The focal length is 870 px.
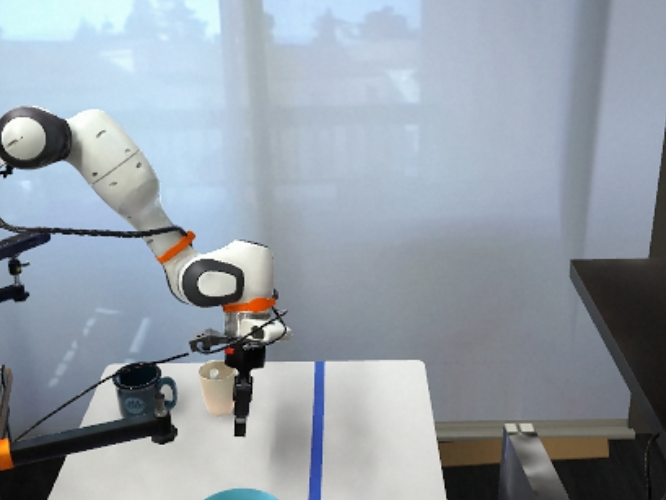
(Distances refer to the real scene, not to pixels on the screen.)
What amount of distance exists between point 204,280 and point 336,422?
0.508 m

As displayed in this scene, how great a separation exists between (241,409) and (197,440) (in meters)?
0.295

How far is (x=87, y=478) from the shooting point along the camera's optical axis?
5.658ft

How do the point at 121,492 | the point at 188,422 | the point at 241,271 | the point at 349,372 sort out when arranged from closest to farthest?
1. the point at 241,271
2. the point at 121,492
3. the point at 188,422
4. the point at 349,372

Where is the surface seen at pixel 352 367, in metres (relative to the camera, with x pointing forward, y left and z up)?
(2.056, -0.046, -0.276)

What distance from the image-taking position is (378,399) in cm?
193.7

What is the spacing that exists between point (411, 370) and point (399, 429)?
22.3cm

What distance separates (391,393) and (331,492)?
0.347 meters

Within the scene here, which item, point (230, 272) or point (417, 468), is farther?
point (417, 468)

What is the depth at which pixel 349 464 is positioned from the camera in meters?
1.743

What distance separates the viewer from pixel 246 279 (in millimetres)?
1581

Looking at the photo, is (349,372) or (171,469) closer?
(171,469)

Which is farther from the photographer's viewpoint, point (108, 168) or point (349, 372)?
point (349, 372)

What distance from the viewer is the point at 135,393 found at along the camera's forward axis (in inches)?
72.53

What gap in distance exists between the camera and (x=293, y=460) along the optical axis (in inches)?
69.28

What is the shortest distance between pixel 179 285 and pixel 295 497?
0.463 metres

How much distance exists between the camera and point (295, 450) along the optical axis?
178.7cm

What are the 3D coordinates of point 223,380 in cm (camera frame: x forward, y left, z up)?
(184.0, 23.0, -27.4)

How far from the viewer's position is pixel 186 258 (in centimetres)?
163.6

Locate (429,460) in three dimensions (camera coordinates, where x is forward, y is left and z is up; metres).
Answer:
(1.751, -0.192, -0.420)

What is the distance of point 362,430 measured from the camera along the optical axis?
1.840 meters

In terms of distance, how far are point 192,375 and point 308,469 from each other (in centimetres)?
43.8

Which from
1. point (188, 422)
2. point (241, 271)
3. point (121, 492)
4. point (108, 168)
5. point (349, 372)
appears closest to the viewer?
point (108, 168)
